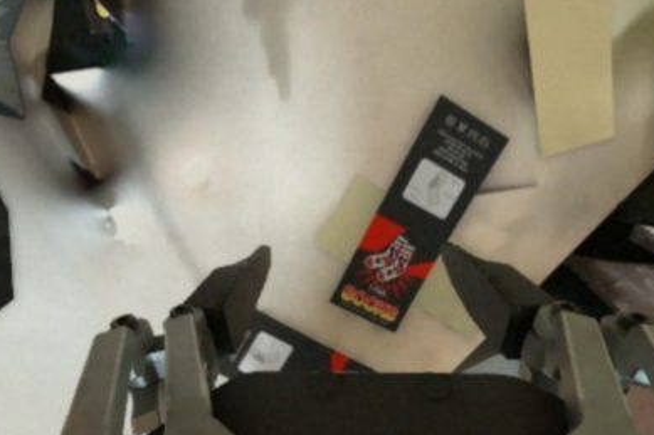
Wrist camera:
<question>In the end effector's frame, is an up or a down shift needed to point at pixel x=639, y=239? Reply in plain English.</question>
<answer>For pointing at pixel x=639, y=239, the required vertical shift in the gripper's frame is down.</answer>
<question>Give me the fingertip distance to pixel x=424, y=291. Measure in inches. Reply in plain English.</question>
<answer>The gap between the jaw tips and pixel x=424, y=291 is about 4.5 in.</answer>
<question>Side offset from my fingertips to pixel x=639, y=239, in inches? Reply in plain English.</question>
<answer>I need to move sideways to line up with pixel x=639, y=239, and the move is 11.2 in right.</answer>
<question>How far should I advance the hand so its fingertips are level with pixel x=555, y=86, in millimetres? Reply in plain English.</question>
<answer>The gripper's remaining advance to be level with pixel x=555, y=86 is 112 mm.</answer>
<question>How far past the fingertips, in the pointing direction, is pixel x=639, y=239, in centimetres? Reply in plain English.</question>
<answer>The approach-axis offset between the TCP and pixel x=639, y=239 is 11.7 cm.</answer>
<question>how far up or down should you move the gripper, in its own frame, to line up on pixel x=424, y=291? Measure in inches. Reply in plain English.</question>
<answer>In the end effector's frame, the vertical correction needed to align with pixel x=424, y=291 is 2.7 in down.</answer>
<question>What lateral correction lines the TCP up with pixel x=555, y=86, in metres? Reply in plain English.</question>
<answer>The left-right offset of pixel x=555, y=86 with respect to the end effector is 0.158 m right.</answer>
